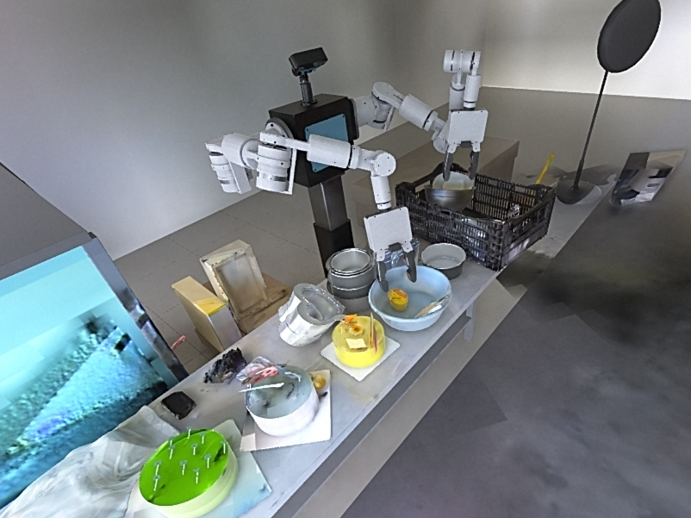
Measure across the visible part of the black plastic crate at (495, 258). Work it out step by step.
Physical size ≈ 72.9 cm
Edges: (395, 200), (547, 234)
Apparent size = √((547 − 395)² + (234 − 200)²) = 156 px
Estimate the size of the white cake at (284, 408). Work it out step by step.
Physical size ≈ 24.3 cm
Edges: (284, 363), (284, 445)
Apparent size = 445 − 363 = 82 px
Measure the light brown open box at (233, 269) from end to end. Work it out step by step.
Physical size ≈ 38.4 cm
Edges: (222, 247), (254, 311)
Apparent size = √((254 − 222)² + (311 − 247)²) = 72 px
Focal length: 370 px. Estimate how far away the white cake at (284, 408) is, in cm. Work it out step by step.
Depth = focal length × physical size ÷ apparent size = 370 × 24.3 ÷ 82 = 109.6 cm
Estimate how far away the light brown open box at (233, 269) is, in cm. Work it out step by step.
Depth = focal length × physical size ÷ apparent size = 370 × 38.4 ÷ 72 = 197.3 cm
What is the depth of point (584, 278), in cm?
253.8
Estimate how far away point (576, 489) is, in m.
1.544
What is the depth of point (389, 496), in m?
1.595
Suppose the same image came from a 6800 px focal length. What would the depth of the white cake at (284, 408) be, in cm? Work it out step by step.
Depth = focal length × physical size ÷ apparent size = 6800 × 24.3 ÷ 82 = 2015.1 cm
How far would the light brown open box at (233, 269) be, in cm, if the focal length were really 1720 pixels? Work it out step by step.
Depth = focal length × physical size ÷ apparent size = 1720 × 38.4 ÷ 72 = 917.3 cm
